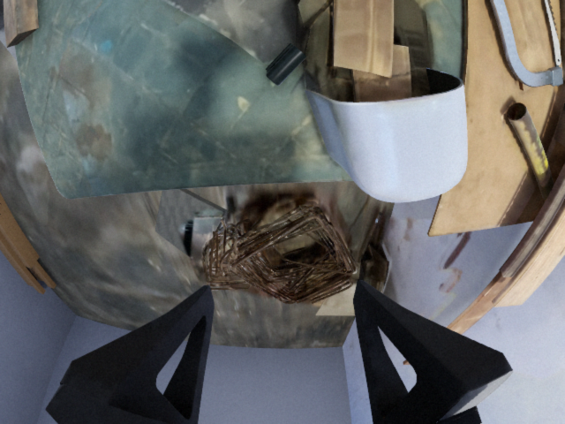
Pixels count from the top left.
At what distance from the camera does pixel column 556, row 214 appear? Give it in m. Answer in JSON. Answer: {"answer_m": 0.168}
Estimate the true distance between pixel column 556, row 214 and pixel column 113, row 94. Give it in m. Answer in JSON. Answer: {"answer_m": 0.509}
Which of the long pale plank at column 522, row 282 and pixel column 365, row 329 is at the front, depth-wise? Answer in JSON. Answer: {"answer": "pixel column 365, row 329"}
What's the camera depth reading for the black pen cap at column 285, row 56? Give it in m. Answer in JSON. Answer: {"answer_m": 0.159}
